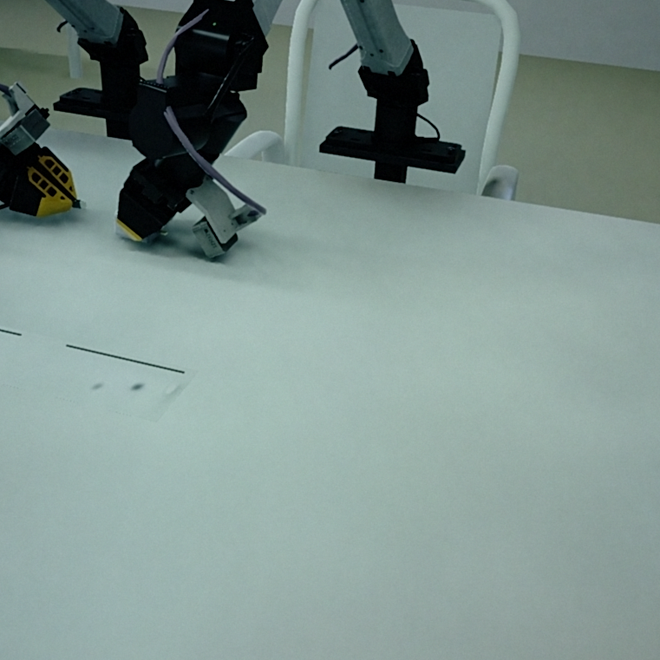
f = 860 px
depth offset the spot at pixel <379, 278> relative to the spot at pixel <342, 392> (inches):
7.7
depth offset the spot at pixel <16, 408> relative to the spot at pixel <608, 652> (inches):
7.2
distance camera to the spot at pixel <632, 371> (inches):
32.3
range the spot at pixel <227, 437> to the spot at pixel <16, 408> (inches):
7.1
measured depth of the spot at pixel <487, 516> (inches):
25.0
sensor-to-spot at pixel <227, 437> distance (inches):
27.6
